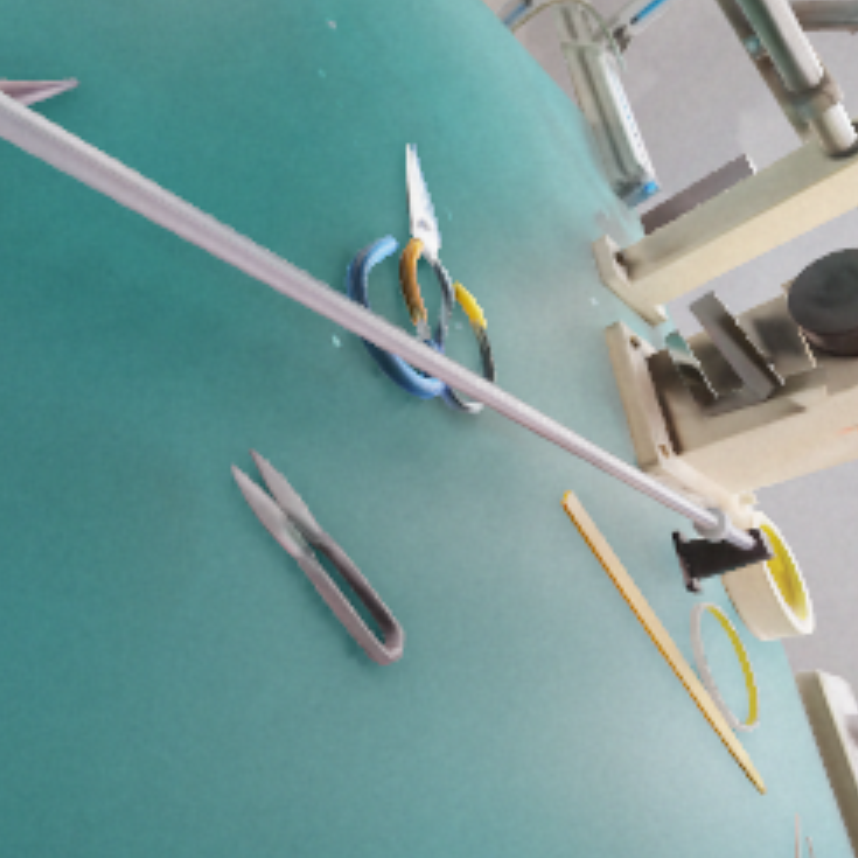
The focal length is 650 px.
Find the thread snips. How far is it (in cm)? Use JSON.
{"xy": [281, 527], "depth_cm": 23.2}
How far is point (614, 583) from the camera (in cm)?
38.6
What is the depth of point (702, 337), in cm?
51.8
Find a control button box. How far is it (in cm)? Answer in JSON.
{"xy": [852, 782], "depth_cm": 49.0}
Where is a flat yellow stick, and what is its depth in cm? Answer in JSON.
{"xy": [611, 562], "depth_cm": 38.9}
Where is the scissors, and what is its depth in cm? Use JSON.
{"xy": [418, 215], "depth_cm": 39.6}
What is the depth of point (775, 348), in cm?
47.2
